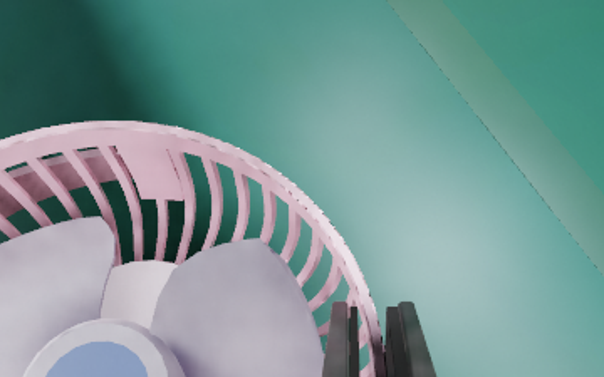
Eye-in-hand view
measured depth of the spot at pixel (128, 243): 23.4 cm.
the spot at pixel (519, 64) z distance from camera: 26.3 cm.
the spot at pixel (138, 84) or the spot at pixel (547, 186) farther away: The spot at pixel (138, 84).
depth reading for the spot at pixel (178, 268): 16.3 cm.
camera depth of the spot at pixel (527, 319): 20.7 cm.
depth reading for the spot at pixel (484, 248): 22.2 cm.
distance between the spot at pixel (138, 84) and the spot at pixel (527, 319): 20.1 cm.
